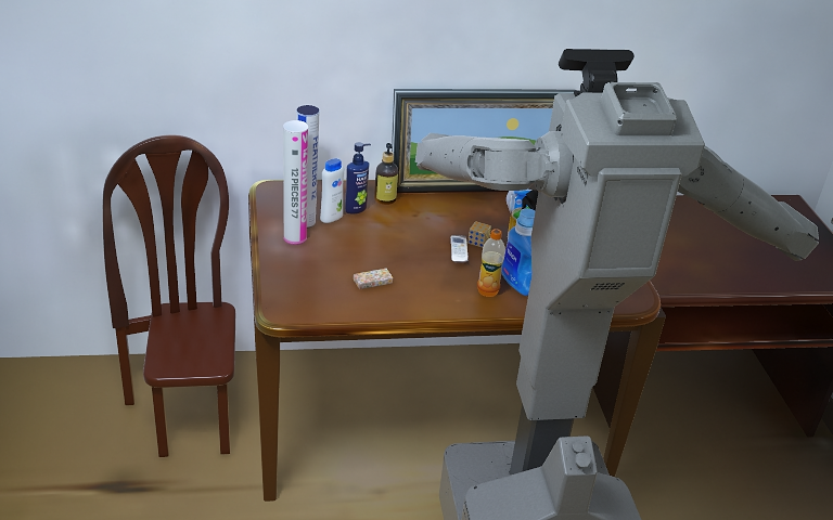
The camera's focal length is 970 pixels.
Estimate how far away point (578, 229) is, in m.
2.171
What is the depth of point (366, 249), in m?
2.989
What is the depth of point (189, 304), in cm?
328.7
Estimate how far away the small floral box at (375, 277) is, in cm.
285.9
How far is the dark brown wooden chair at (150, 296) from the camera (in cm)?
314.2
